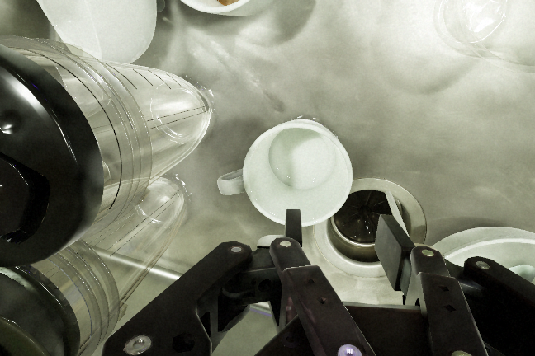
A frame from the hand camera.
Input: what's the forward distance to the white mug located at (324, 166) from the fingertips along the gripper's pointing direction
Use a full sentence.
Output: The along-axis distance from the fingertips to the white mug located at (324, 166) works out to 3in.
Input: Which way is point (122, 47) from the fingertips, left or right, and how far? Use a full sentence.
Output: The left-right offset of point (122, 47) with respect to the end effector is 6in left.
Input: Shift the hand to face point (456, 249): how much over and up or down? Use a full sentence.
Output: Depth aside, aligning with point (456, 249) needs a move of 4in right and 2in down.
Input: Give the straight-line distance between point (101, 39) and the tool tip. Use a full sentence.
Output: The separation between the fingertips and point (101, 39) measures 7in.
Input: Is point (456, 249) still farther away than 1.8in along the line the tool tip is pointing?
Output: yes
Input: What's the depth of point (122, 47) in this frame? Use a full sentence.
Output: The camera is separated from point (122, 47) by 8in.
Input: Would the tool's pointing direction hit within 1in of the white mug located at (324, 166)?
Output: yes
